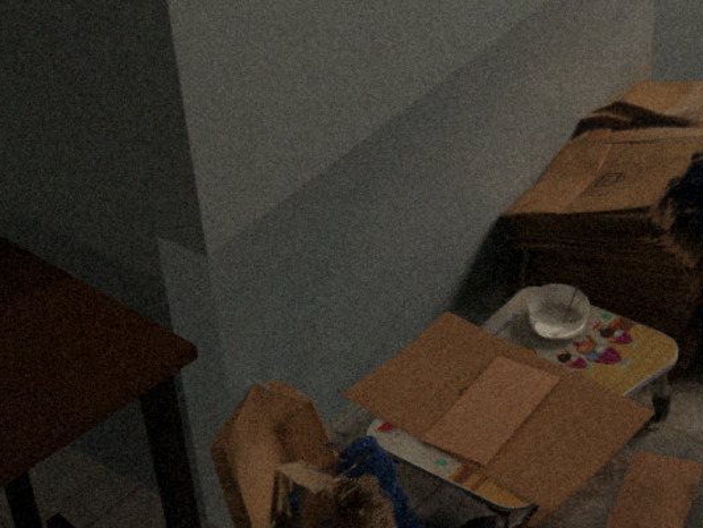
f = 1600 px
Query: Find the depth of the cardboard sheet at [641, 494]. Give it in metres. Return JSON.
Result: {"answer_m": 3.09}
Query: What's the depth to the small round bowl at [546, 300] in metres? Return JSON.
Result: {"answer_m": 3.20}
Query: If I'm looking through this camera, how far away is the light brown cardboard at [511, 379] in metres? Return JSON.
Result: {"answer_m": 3.02}
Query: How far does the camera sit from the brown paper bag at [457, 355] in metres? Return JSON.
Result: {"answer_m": 3.10}
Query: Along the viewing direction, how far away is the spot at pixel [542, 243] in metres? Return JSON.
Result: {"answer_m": 3.38}
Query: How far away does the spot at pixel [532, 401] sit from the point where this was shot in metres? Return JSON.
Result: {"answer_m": 2.96}
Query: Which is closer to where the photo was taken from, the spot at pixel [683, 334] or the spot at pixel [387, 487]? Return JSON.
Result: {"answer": "spot at pixel [387, 487]"}
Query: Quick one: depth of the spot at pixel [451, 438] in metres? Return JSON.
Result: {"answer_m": 2.91}
